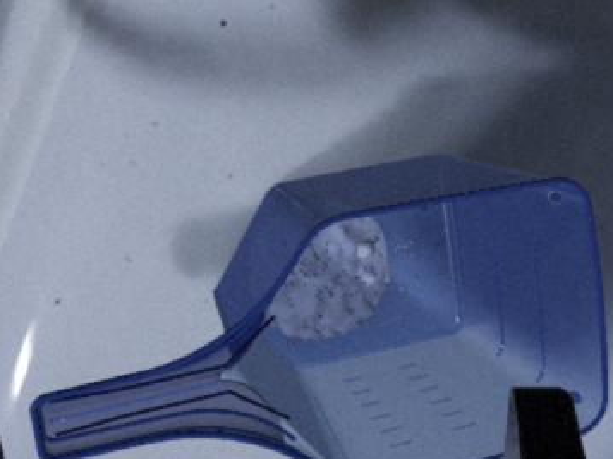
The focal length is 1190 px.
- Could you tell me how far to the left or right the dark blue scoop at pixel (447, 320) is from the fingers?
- 33 millimetres right
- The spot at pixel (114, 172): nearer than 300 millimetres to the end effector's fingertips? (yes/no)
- yes
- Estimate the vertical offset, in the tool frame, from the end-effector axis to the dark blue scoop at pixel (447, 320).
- 125 millimetres down
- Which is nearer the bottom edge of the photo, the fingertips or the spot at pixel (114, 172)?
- the fingertips
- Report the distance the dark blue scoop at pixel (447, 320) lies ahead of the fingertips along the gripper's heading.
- ~157 millimetres
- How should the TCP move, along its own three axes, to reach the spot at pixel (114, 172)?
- 55 millimetres left, 72 millimetres down, 153 millimetres forward
